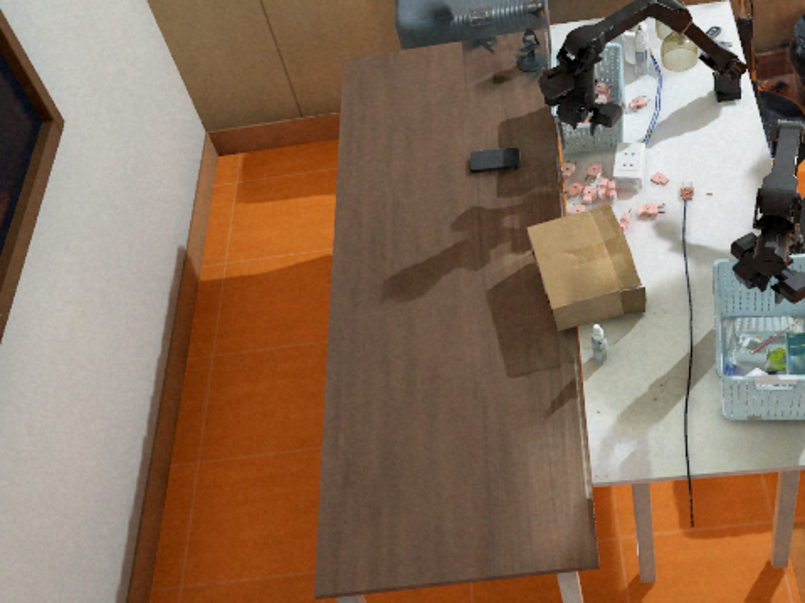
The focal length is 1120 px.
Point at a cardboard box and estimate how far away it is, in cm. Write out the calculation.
Position in the image: (580, 262)
Edges: (542, 282), (631, 256)
Apparent span = √((631 - 542)² + (282 - 256)²) = 93 px
Real span ≈ 20.5 cm
Depth = focal length · real span / apparent span = 1120 · 20.5 / 93 = 246.9 cm
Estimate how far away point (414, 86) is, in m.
3.149
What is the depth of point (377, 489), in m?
2.332
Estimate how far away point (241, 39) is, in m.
3.774
